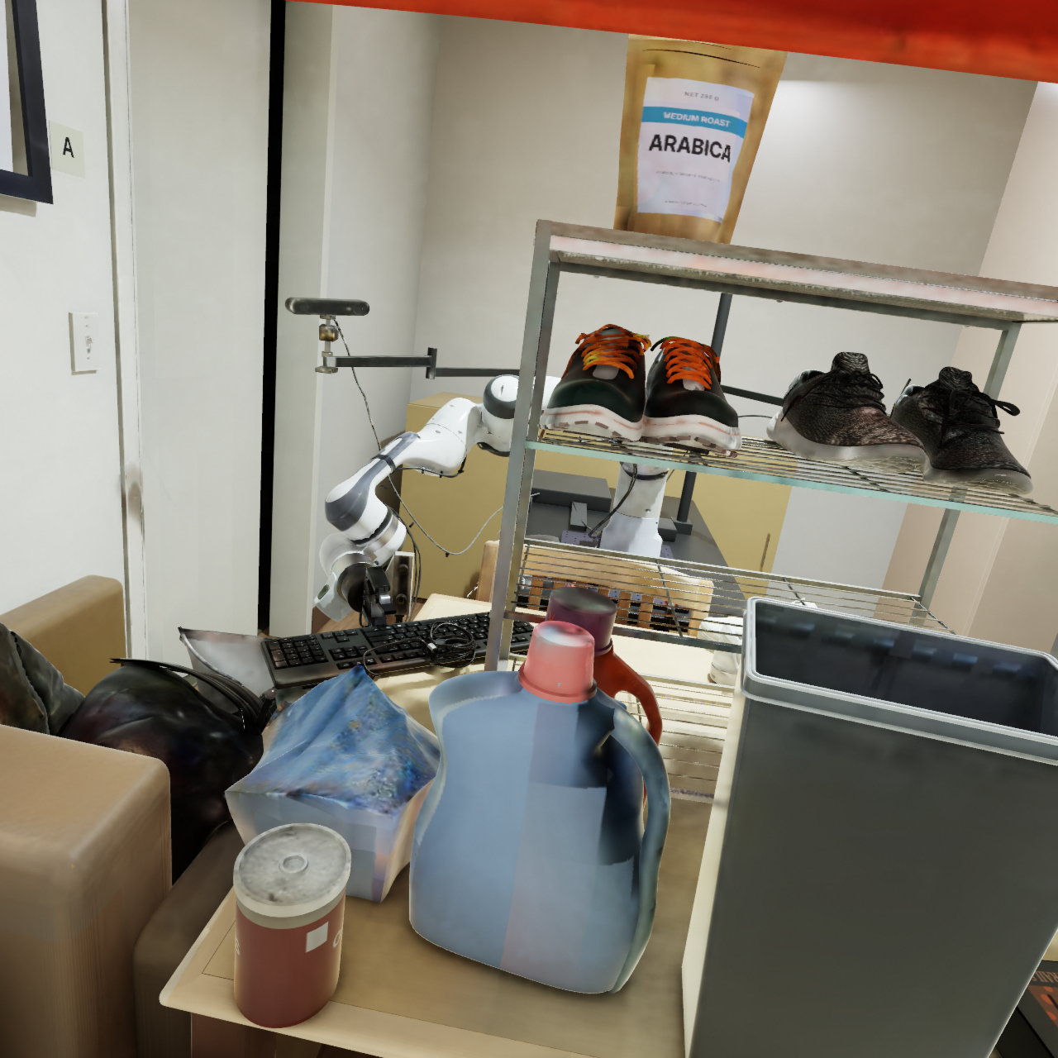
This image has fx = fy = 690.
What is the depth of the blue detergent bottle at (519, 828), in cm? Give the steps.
Real size ≈ 21.2 cm
Endpoints: (417, 817), (665, 845)
Size in pixels = √((665 − 417)² + (845 − 817)²) = 250 px
Distance = focal length × real size / size in pixels = 690 × 21.2 / 250 = 58.5 cm
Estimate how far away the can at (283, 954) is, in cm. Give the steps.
Real size ≈ 8.0 cm
Endpoints: (234, 954), (340, 956)
Size in pixels = √((340 − 234)² + (956 − 954)²) = 106 px
Distance = focal length × real size / size in pixels = 690 × 8.0 / 106 = 52.1 cm
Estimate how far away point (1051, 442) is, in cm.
176.3
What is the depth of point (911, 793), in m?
0.412
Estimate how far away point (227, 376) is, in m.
2.154
